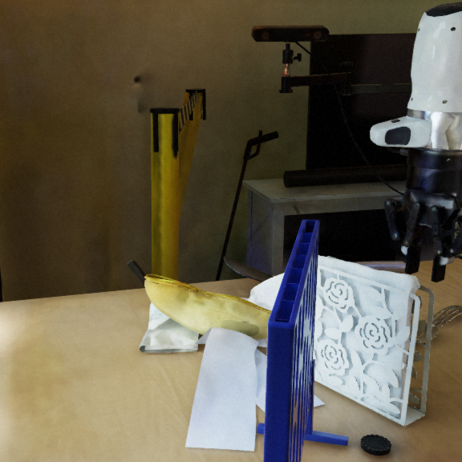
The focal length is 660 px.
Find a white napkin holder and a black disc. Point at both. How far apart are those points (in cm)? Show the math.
White napkin holder: pixel (380, 313), depth ≈ 74.3 cm
Black disc: pixel (378, 449), depth ≈ 69.1 cm
Offset across the image ≈ 13.7 cm
Depth offset = 74.3 − 69.1 = 5.2 cm
Distance = √(offset across the image² + depth offset²) = √(13.7² + 5.2²) = 14.7 cm
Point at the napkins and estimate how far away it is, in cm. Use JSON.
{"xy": [387, 276], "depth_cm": 74.0}
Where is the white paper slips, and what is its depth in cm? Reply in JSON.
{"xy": [226, 364], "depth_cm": 83.8}
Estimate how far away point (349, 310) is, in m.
0.784
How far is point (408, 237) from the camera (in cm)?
91.4
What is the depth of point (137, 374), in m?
0.867
